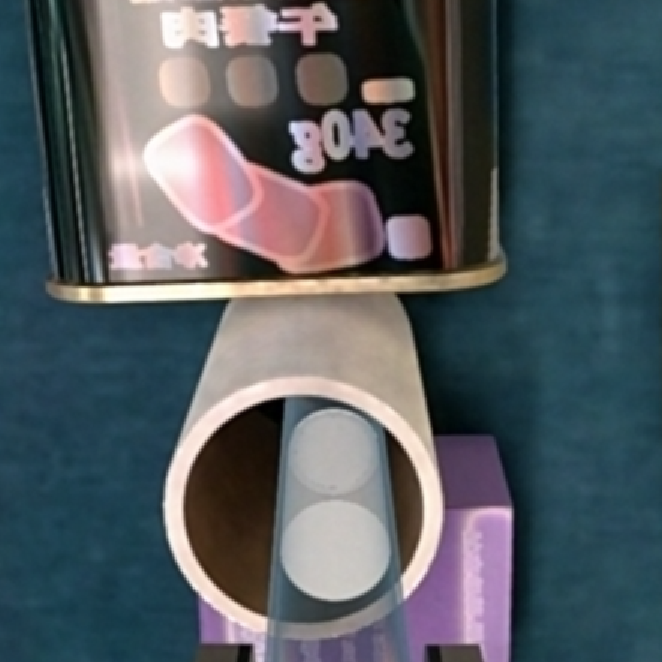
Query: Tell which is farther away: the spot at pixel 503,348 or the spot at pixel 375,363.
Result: spot at pixel 503,348
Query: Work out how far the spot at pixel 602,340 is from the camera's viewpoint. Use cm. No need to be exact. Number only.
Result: 31
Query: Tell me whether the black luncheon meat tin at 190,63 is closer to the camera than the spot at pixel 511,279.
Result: Yes
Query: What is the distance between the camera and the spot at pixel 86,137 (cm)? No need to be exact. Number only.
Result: 25
